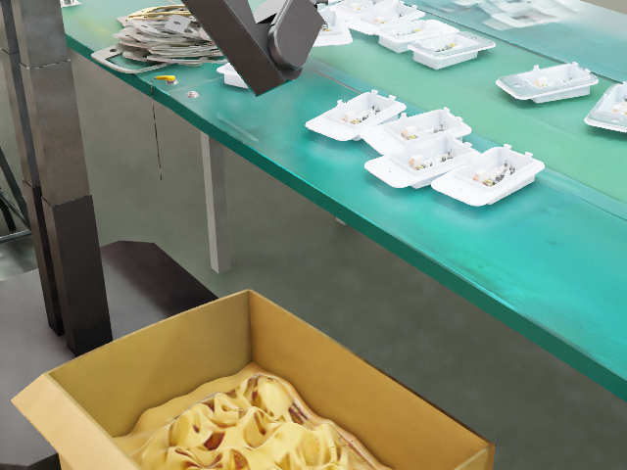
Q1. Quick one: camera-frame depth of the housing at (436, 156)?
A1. 1.6 metres.

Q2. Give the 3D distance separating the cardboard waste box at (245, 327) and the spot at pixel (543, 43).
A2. 0.9 metres.

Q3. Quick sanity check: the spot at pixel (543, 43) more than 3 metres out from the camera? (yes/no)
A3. No.

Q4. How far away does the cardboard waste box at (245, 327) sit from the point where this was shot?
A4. 1.8 metres.

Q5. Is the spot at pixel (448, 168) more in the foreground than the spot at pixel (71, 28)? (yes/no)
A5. Yes.

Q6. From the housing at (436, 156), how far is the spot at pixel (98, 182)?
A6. 1.8 metres.

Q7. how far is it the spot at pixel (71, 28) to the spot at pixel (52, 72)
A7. 0.6 metres.

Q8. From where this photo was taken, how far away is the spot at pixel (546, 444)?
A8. 2.1 metres.

